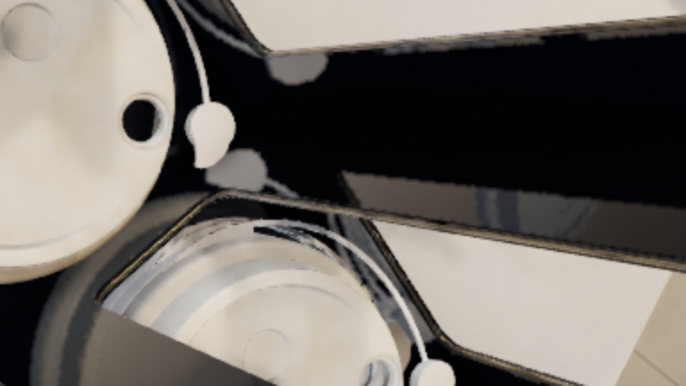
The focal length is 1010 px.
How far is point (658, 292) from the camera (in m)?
0.364
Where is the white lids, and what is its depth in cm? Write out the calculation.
Pixel: (290, 336)
Edge pixels: (180, 252), (453, 375)
Size in the image = sqrt((453 - 180)^2 + (375 - 252)^2) = 299 px
Real size ≈ 8.4 cm
Depth = focal length * real size / size in the image = 1010 * 8.4 / 299 = 28.4 cm
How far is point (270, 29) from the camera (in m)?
0.343
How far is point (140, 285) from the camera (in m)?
0.259
